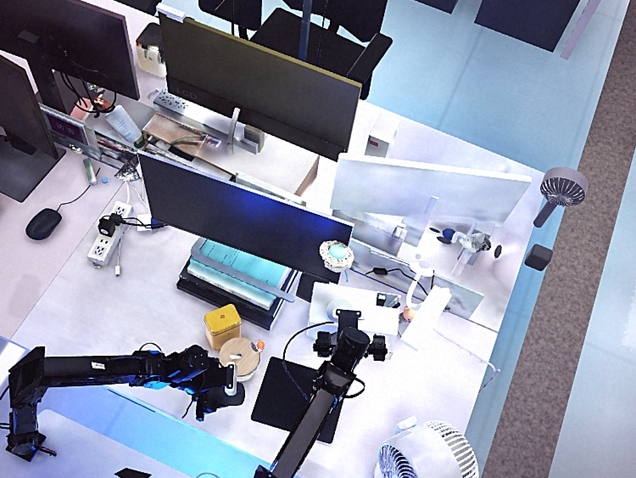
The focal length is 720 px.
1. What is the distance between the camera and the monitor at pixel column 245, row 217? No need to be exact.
approximately 6 ft
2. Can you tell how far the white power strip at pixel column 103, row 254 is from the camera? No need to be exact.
approximately 7 ft
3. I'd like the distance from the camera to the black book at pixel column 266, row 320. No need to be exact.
approximately 6 ft
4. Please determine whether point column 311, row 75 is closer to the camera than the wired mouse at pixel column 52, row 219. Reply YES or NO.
YES
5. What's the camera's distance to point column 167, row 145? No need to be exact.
approximately 7 ft
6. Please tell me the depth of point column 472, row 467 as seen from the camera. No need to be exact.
approximately 5 ft
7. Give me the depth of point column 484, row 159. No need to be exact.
approximately 8 ft
